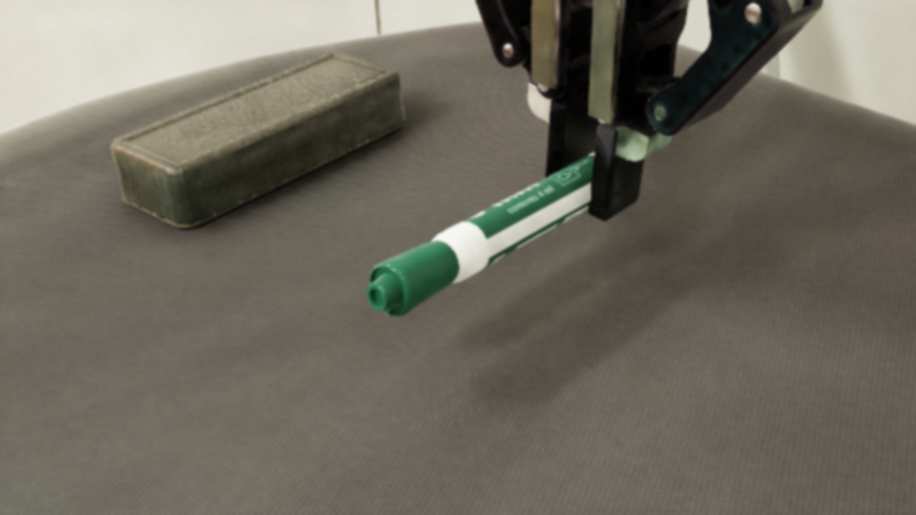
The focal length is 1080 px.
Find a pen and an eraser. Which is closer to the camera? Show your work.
Pen: at (550, 202), depth ≈ 36.3 cm
Eraser: at (322, 92), depth ≈ 48.3 cm
Depths: 36.3 < 48.3
Answer: pen
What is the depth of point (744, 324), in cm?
36.5
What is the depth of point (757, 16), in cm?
29.9
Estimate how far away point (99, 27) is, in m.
1.17
